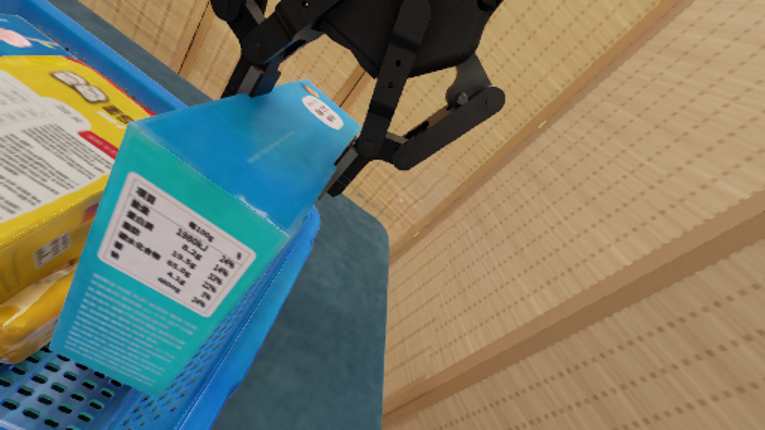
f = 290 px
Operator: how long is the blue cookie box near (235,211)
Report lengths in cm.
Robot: 15.4 centimetres
